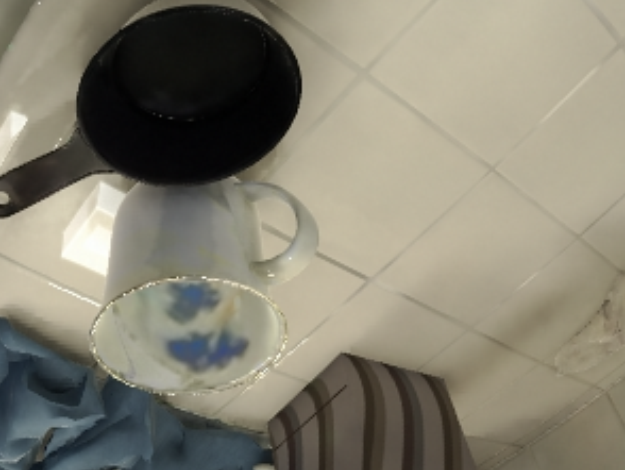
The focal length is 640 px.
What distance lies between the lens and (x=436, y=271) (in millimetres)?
432

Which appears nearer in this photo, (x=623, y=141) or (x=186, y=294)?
(x=186, y=294)

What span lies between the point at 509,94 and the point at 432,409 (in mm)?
262

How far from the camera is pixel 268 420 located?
52.5cm

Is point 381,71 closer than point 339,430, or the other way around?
point 381,71

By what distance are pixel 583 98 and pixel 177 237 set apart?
248 millimetres

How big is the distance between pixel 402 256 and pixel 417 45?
0.498 ft

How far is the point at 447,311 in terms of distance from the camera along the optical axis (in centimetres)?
46.5

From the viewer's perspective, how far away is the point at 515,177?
1.264 ft

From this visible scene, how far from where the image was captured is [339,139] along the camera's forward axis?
1.131 feet

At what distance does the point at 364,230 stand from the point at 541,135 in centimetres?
12.4

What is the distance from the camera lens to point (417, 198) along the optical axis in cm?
38.3

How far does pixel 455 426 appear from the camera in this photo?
1.599 feet

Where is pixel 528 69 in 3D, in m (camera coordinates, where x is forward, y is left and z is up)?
(0.332, -0.120, 0.091)

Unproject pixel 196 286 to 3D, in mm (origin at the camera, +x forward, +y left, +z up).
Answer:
(358, 65, -30)

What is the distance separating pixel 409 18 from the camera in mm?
301

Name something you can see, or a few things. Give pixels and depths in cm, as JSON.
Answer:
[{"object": "striped tissue box", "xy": [362, 422], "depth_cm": 43.1}, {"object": "white mug", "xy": [192, 245], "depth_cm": 27.3}]

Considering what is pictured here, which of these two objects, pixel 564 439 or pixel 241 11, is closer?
pixel 241 11
